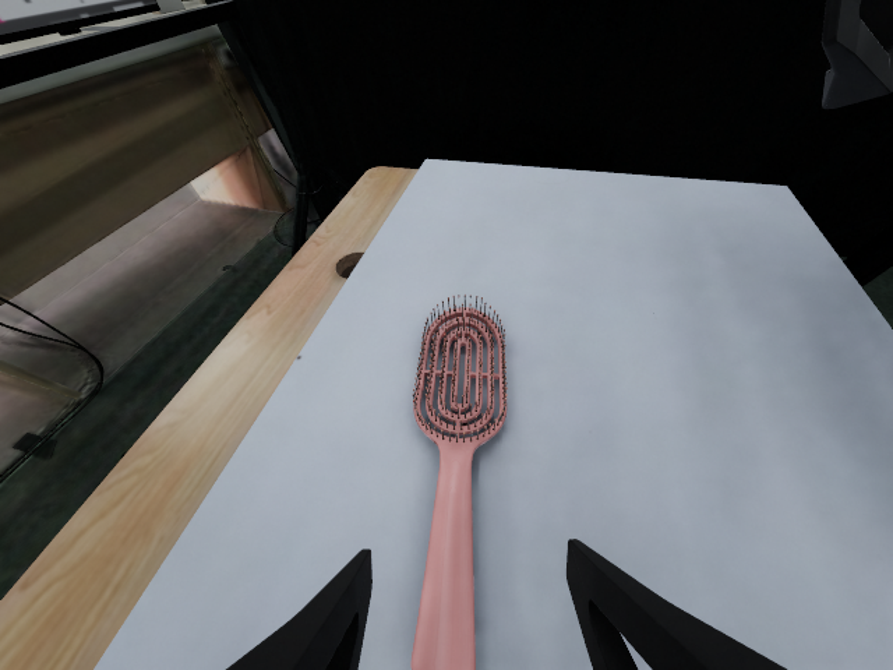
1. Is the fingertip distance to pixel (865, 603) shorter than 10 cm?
No.
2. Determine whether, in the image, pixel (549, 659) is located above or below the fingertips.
Below.
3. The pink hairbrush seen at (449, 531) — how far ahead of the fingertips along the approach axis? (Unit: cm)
About 6.8 cm.
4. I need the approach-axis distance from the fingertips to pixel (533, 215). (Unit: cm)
About 31.7 cm.
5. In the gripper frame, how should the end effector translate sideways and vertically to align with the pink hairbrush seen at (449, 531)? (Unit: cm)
Left by 0.5 cm; down by 4.6 cm.
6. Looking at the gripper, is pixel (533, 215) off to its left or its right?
Right.
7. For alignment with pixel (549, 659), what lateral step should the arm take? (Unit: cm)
Right by 4.5 cm.
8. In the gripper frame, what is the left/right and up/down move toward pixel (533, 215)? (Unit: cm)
Right by 10.3 cm; up by 18.3 cm.
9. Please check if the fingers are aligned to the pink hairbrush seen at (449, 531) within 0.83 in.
No.
